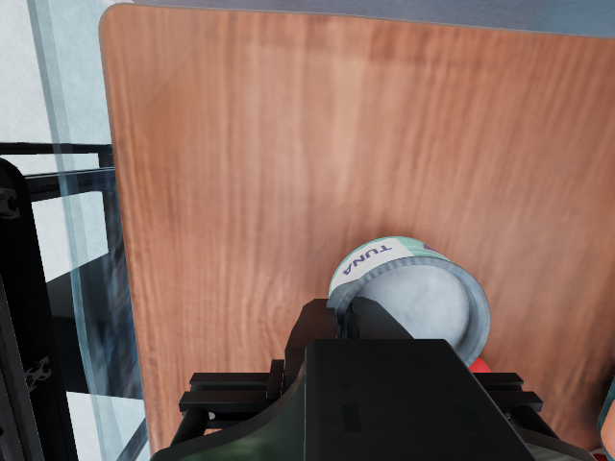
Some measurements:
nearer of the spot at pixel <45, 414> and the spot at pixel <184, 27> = the spot at pixel <184, 27>
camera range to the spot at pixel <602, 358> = 16.7 cm
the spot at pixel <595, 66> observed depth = 12.4 cm
